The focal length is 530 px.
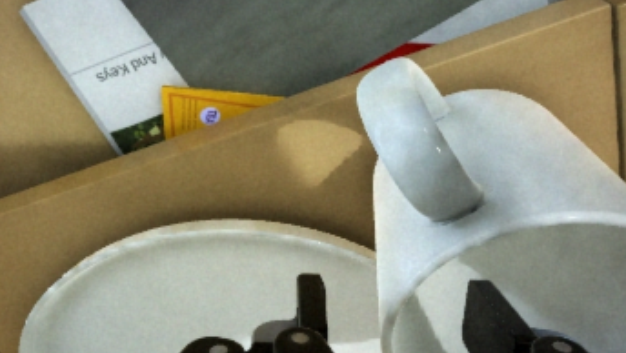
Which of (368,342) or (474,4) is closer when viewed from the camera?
(474,4)

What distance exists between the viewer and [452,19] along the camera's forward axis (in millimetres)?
240

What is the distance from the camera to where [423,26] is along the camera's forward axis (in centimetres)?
23.9

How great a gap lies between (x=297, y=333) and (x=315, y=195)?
13.4cm

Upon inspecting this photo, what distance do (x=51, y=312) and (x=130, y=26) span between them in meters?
0.160

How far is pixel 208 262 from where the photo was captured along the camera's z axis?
0.874 feet

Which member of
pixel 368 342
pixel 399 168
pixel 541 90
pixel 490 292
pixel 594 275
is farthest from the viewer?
pixel 368 342

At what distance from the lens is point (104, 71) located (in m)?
0.250

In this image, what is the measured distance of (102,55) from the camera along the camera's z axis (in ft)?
0.806

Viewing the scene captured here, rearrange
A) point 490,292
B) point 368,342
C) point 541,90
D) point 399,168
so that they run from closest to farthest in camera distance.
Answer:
point 399,168, point 490,292, point 541,90, point 368,342

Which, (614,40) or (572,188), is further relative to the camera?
(614,40)

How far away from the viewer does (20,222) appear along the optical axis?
10.26 inches

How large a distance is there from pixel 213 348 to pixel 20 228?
0.641ft

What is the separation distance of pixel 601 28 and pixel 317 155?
0.396 feet

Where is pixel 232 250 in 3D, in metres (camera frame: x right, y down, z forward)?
(-0.041, 0.037, 0.262)

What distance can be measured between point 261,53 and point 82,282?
5.96 inches

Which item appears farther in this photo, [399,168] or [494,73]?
[494,73]

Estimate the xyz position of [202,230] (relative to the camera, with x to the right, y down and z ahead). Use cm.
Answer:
(-5.0, 2.4, 23.6)

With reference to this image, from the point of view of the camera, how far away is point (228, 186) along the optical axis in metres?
0.249

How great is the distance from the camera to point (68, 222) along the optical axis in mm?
261

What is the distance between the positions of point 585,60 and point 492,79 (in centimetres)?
3.5

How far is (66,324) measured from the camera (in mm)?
292

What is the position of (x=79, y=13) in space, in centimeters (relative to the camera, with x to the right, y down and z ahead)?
(-10.4, -7.2, 23.5)
